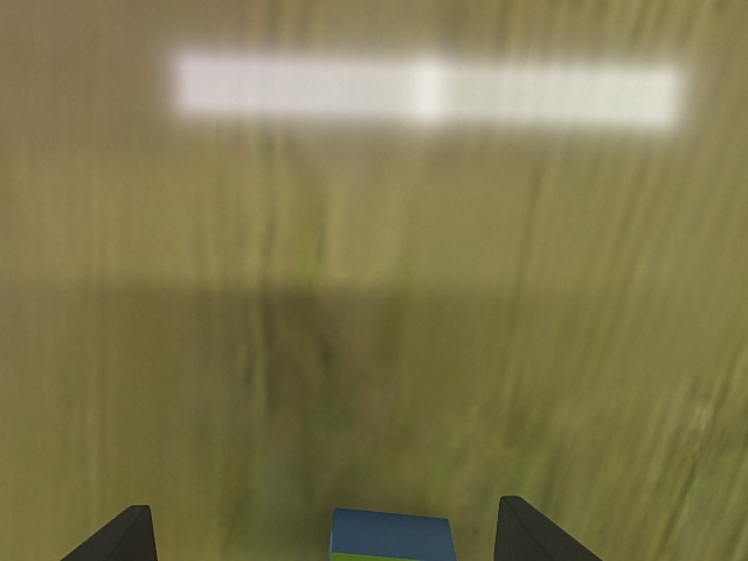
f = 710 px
Operator: how much to nudge the hand left or right for the long blue brick at pixel (369, 525)
Robot: For the long blue brick at pixel (369, 525): 0.4 inches to the right.
Operator: Q: fingertip offset to the surface at (392, 541) in gripper frame?
Robot: 0.6 inches to the right, 2.1 inches down and 2.1 inches forward to get there.
Operator: How far past the fingertips, in the pointing direction, is the long blue brick at pixel (369, 525)?
Robot: Approx. 2.3 inches.
Operator: Along the tool's pointing axis, how far past the tip is the surface at (355, 512)?
Robot: I'd say 2.6 inches.
Operator: Sighting down the gripper, is the surface at (355, 512) within 1 inch of that line?
Robot: no
